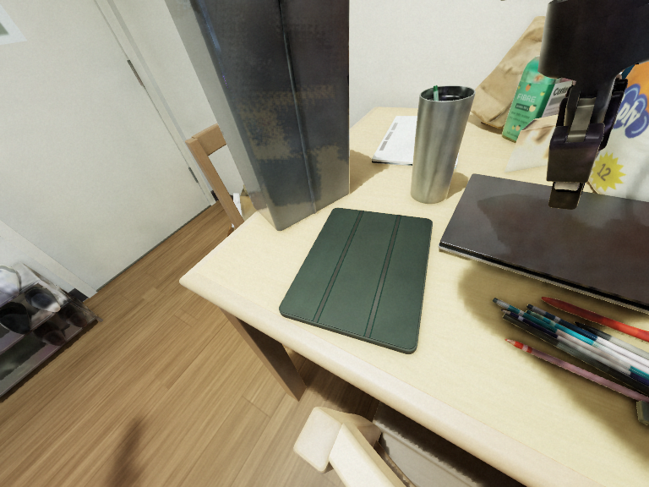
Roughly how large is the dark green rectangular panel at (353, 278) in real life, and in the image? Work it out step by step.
Real span ≈ 19.3 cm
Endpoints: (298, 271), (425, 287)
Span in the image = √((425 - 298)² + (287 - 271)²) = 128 px
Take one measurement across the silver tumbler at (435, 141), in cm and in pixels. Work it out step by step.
Real span ≈ 7.8 cm
Endpoints: (415, 136), (459, 148)
Span in the image = √((459 - 415)² + (148 - 136)²) = 46 px
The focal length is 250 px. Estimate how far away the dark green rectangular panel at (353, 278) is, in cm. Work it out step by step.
Depth = focal length × real span / span in the image = 250 × 19.3 / 128 = 37.7 cm
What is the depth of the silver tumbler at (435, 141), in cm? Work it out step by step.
Depth = focal length × real span / span in the image = 250 × 7.8 / 46 = 42.4 cm
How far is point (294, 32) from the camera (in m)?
0.32
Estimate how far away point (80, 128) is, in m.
1.26
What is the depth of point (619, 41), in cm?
16.1
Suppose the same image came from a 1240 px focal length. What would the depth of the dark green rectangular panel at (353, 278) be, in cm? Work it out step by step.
Depth = focal length × real span / span in the image = 1240 × 19.3 / 128 = 187.0 cm
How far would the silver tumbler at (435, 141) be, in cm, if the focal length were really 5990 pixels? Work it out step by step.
Depth = focal length × real span / span in the image = 5990 × 7.8 / 46 = 1015.7 cm
